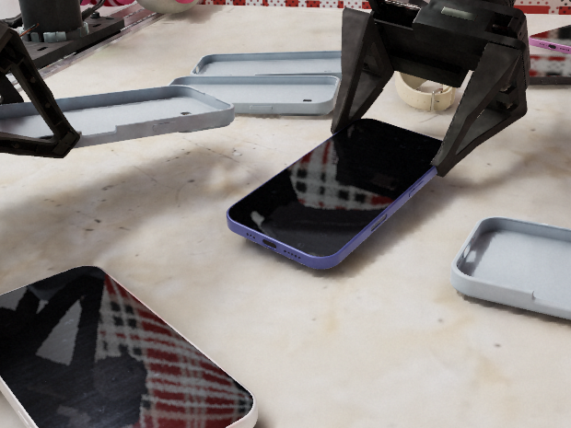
Prompt: Which one's nearer, point column 558, row 144 or point column 195, row 310?
Response: Point column 195, row 310

Prompt: Identify whichever of point column 271, row 227 and the blue phone case at column 95, row 123 lies farther from the camera.
Response: The blue phone case at column 95, row 123

Prompt: How far does point column 29, row 194 lie from the point of view of this shot?
Response: 45.9 centimeters

Prompt: i need the depth for point column 519, row 205
Response: 42.4 centimeters

Prompt: Estimate depth: point column 227, row 117.
Response: 46.2 centimeters

Prompt: distance from camera to point column 493, row 132?
Response: 45.1 centimeters

Prompt: Now find how far the blue phone case at column 95, row 123 is from point column 558, row 144.
Response: 31.7 centimeters

